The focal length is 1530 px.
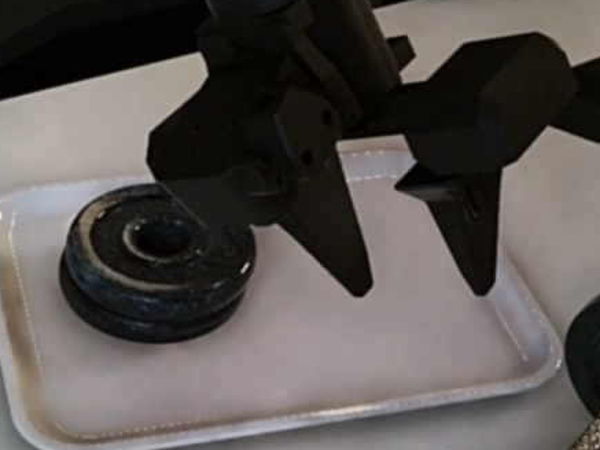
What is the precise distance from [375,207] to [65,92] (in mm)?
205

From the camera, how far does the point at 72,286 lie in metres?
0.73

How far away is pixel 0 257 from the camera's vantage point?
0.77 m

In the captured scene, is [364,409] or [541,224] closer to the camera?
[364,409]

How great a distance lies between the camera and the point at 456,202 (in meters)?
0.58

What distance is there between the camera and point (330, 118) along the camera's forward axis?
546 mm

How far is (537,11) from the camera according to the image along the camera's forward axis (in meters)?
1.02

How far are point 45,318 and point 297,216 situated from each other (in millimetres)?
161

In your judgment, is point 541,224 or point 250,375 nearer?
point 250,375

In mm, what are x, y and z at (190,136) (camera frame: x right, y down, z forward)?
(-41, -33, 568)

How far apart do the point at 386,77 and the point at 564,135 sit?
0.34 m

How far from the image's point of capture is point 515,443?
70.4cm

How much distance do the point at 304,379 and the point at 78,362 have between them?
0.11m

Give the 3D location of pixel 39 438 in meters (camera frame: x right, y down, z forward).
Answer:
(-0.113, 0.093, 0.663)

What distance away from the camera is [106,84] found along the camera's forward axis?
911 millimetres

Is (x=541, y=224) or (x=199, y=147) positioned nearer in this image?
(x=199, y=147)

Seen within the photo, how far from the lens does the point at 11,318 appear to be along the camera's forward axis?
2.388 ft
